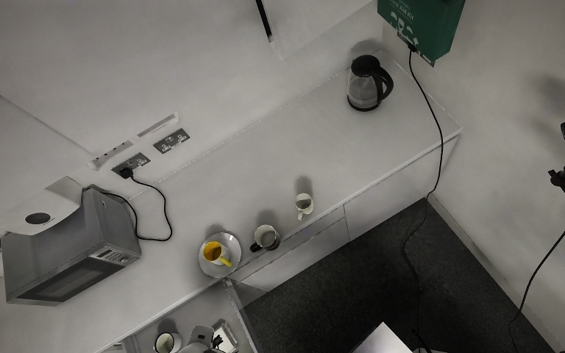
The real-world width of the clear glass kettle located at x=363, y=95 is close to 0.6 feet.
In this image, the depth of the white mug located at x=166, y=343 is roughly 5.1 feet.
